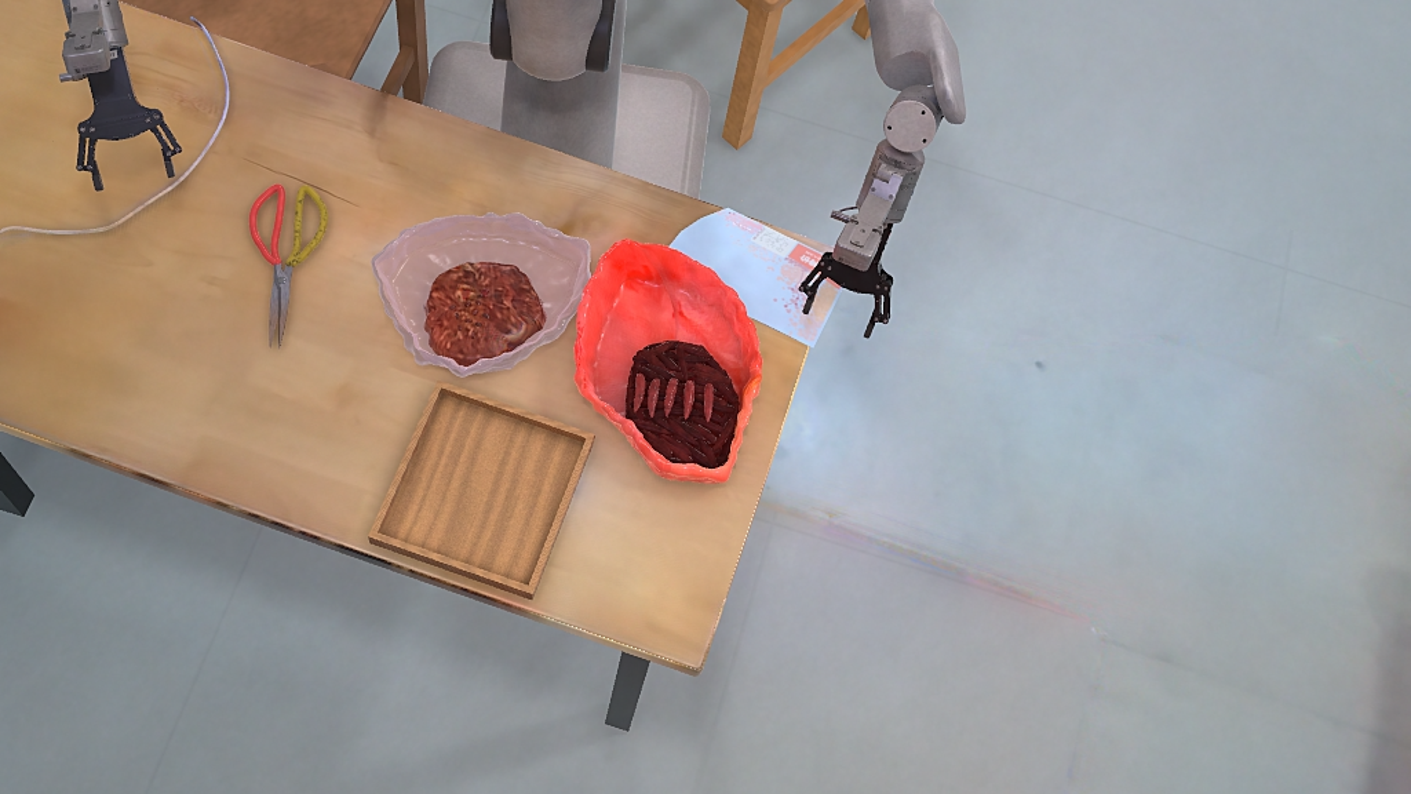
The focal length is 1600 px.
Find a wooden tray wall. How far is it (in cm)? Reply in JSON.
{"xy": [583, 434], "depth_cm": 190.4}
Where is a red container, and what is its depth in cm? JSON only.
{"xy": [641, 297], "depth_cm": 201.0}
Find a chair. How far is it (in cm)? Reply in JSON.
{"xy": [761, 66], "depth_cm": 277.1}
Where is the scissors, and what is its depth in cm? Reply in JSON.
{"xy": [279, 302], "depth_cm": 195.0}
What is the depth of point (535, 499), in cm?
188.3
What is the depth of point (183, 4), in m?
2.47
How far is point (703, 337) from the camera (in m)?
2.00
